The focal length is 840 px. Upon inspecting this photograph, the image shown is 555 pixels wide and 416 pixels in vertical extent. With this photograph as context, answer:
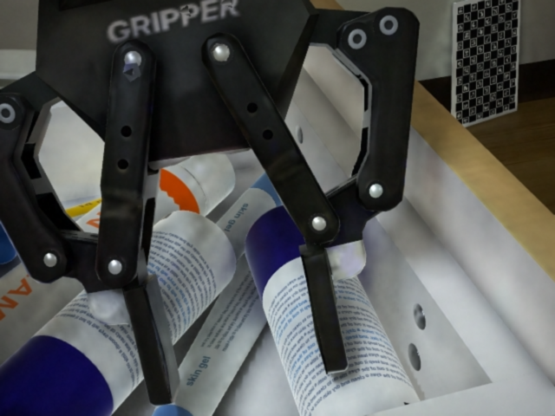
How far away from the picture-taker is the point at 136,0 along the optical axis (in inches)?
9.44

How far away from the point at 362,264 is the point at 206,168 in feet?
0.47

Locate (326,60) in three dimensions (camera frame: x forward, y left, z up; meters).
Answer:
(0.375, -0.022, 0.066)

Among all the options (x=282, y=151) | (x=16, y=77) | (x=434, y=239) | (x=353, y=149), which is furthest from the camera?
(x=16, y=77)

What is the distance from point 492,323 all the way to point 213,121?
10.4 centimetres

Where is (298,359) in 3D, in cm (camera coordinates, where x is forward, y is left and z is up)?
(27.7, -0.7, -5.0)

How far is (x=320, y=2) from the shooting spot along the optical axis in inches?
15.66

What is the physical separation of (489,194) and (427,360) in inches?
2.40

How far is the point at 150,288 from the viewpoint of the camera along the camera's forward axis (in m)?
0.25

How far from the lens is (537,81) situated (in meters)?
1.97

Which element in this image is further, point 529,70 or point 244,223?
point 529,70

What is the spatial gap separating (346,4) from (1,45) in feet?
2.25

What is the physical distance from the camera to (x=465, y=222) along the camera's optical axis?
271mm

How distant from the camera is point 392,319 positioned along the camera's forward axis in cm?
30.7

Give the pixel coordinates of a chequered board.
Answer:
(473, 96)

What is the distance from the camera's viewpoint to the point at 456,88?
1.86m

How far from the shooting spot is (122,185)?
0.24 m

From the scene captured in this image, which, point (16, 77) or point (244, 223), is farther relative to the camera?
point (16, 77)
